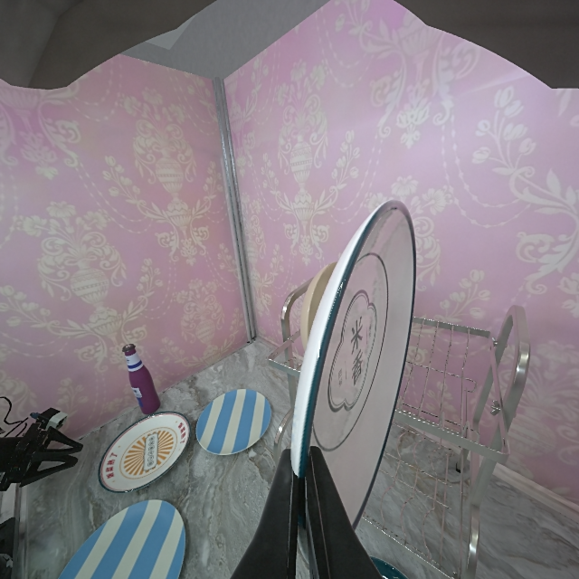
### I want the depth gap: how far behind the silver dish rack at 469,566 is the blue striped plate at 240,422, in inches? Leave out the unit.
13.7

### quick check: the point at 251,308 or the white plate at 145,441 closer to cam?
white plate at 145,441

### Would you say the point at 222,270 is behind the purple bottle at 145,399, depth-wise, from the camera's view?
Yes

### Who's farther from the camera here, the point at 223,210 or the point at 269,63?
point at 223,210

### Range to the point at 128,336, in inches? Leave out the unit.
28.9

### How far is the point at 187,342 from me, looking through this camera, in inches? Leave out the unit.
34.5

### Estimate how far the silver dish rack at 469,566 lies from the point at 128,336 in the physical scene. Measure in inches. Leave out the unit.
34.5

